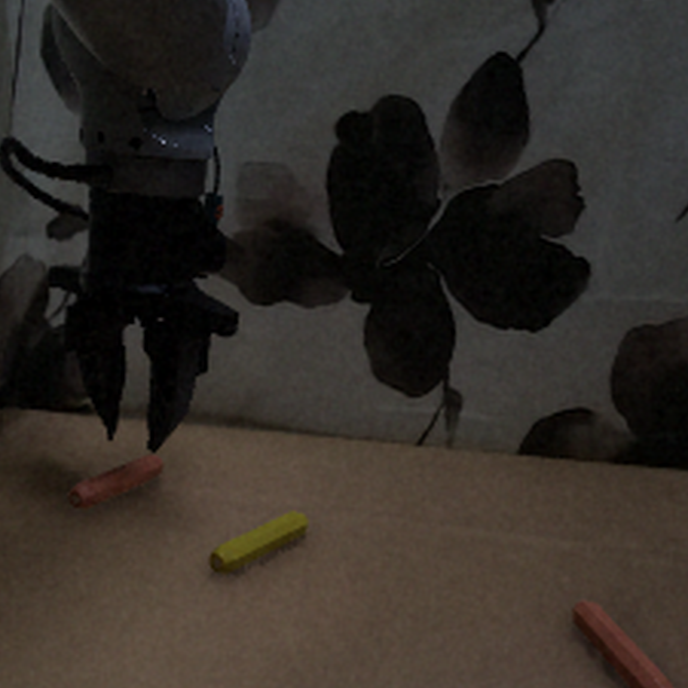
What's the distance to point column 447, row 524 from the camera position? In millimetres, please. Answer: 644 mm
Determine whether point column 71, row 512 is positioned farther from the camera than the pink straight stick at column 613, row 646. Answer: yes
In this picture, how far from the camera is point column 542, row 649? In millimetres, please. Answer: 503 mm
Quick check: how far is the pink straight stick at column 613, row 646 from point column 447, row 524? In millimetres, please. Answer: 173 mm
